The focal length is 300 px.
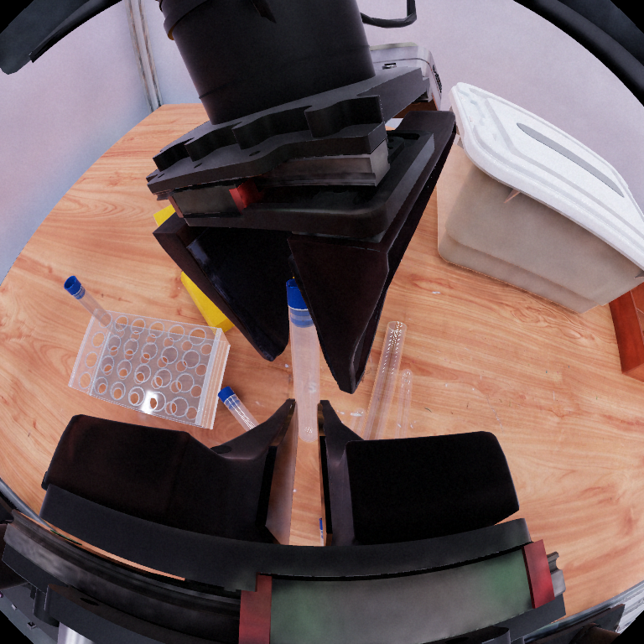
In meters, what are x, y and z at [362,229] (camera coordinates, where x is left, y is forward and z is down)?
(-0.007, 0.050, -0.016)

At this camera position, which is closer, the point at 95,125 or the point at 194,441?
the point at 194,441

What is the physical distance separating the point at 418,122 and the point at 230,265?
93mm

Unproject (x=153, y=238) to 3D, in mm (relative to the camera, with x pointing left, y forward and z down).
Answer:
(195, 299, -97)

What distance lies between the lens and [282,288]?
13.4cm

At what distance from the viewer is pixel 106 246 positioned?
29.0cm

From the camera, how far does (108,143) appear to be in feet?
1.411

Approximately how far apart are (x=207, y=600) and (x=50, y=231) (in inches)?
19.93

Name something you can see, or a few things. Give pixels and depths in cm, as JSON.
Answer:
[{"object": "capped test tube", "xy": [83, 301], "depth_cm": 18.0}, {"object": "large clear test tube", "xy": [386, 381], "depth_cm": 22.9}, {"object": "small clear test tube", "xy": [407, 395], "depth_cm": 23.2}, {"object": "clear plastic test tube rack", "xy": [200, 410], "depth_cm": 19.1}, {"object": "white lidded storage box", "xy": [584, 184], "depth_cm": 17.6}, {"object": "plastic bin", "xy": [589, 269], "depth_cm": 22.2}]

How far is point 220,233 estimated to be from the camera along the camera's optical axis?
0.098 meters

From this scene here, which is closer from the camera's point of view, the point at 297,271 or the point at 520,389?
the point at 297,271

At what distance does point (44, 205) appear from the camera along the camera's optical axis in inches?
13.19

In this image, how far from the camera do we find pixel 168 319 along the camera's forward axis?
25.7cm

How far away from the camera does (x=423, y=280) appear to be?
30.0 cm

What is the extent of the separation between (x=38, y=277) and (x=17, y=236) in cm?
16.6

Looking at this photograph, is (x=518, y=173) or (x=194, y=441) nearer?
(x=194, y=441)

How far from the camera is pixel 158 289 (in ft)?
0.886

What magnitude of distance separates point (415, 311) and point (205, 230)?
0.231 m
